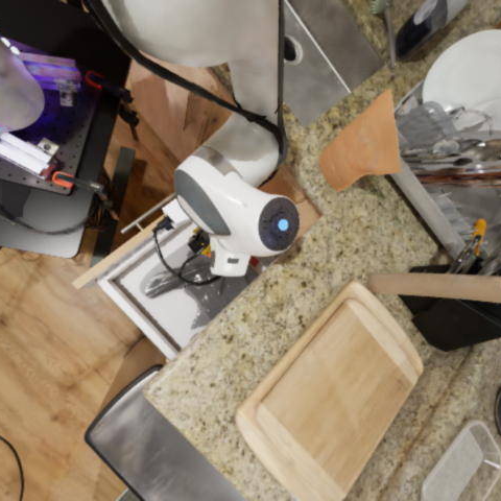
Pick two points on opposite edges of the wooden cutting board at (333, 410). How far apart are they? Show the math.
Real span ≈ 36.2 cm
Opposite edges: (290, 464), (393, 338)
Span in the image = sqrt((393 - 290)^2 + (464 - 338)^2) = 163 px
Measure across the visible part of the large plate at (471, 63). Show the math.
Real span ≈ 16.0 cm
Opposite edges: (468, 35), (481, 104)
Span in the image = sqrt((481 - 468)^2 + (104 - 35)^2) = 70 px
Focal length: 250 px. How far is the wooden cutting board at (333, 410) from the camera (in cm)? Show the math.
Distance = focal length * real span / span in the image = 250 * 36.2 / 163 = 55.5 cm
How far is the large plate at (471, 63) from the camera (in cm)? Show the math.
Distance = focal length * real span / span in the image = 250 * 16.0 / 70 = 57.1 cm
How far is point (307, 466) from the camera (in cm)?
52.4
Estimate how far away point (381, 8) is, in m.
0.720
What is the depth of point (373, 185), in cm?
68.9
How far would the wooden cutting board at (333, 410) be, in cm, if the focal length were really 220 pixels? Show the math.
Distance = focal length * real span / span in the image = 220 * 36.2 / 163 = 48.9 cm
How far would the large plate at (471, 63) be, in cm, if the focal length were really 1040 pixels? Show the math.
Distance = focal length * real span / span in the image = 1040 * 16.0 / 70 = 237.7 cm
